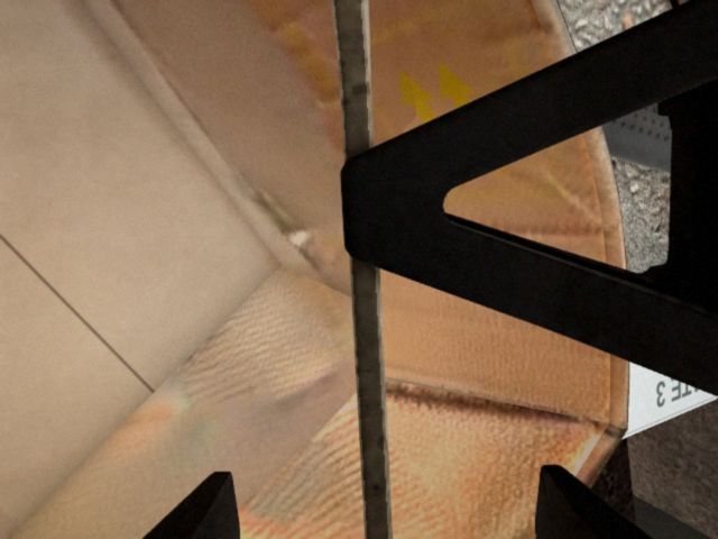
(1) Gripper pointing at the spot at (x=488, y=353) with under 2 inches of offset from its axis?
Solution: nope
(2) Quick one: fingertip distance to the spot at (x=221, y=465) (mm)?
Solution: It's 273 millimetres.
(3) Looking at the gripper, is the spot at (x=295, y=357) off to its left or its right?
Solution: Going by the photo, left.
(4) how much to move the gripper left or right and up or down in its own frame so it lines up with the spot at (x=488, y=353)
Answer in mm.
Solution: The in-plane displacement from the gripper axis to the spot at (x=488, y=353) amounts to 52 millimetres to the right and 74 millimetres down.
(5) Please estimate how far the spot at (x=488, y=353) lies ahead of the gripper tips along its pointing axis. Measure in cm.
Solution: 16 centimetres or so.
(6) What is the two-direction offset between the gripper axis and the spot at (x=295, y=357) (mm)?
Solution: You'd move 44 millimetres to the left and 132 millimetres down.
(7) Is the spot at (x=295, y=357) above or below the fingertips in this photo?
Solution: The spot at (x=295, y=357) appears above the fingertips in the photo.
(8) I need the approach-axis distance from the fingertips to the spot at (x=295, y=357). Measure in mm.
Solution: Approx. 247 millimetres.
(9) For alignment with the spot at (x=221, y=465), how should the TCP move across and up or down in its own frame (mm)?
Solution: In the end effector's frame, pointing the fingers straight at the spot at (x=221, y=465) calls for a shift of 81 millimetres to the left and 170 millimetres down.
